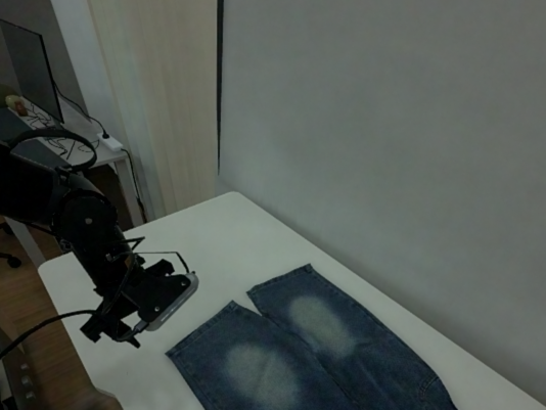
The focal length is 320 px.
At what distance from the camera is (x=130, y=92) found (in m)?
1.631

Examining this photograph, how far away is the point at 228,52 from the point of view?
955 millimetres

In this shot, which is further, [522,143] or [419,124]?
[419,124]

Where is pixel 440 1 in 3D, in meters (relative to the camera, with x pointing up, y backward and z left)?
(0.295, -0.557, -0.256)

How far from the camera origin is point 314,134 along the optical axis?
0.821m

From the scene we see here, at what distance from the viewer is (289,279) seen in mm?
766

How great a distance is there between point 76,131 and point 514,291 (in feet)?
6.665

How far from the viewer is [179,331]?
63.6 centimetres

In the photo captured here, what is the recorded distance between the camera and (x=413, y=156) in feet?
2.141

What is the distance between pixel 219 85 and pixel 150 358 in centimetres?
77.7

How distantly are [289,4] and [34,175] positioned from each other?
64.6 cm

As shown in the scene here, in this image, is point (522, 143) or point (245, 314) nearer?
point (522, 143)

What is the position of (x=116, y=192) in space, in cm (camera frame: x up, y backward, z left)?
(2.9, -185.5, 87.8)

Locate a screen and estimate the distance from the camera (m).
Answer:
[33, 57], 1.560 m

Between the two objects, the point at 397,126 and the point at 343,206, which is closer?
the point at 397,126

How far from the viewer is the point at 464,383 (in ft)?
1.819

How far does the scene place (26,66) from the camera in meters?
1.666

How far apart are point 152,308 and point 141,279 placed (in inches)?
1.68
